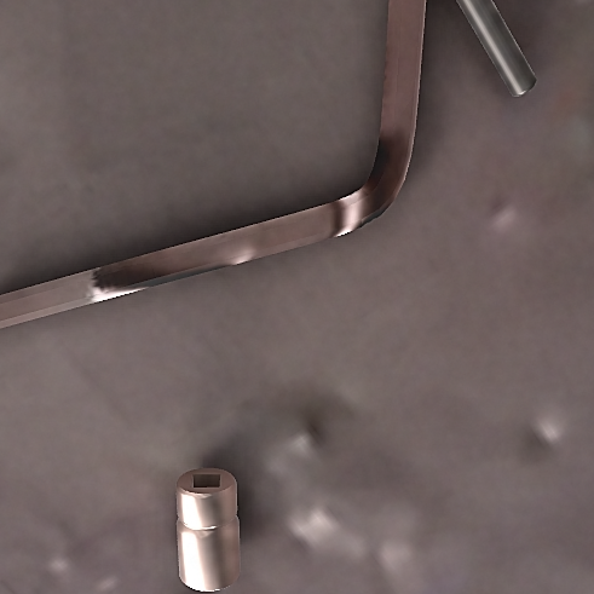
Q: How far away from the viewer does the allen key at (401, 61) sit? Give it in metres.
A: Approximately 0.105 metres.
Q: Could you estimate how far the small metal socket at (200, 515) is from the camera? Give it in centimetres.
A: Approximately 12.3 centimetres.
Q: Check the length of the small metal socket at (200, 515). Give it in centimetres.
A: Approximately 2.8 centimetres.
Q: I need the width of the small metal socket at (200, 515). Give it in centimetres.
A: Approximately 1.5 centimetres.
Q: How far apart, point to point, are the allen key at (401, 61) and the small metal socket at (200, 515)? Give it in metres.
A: Approximately 0.101 metres.
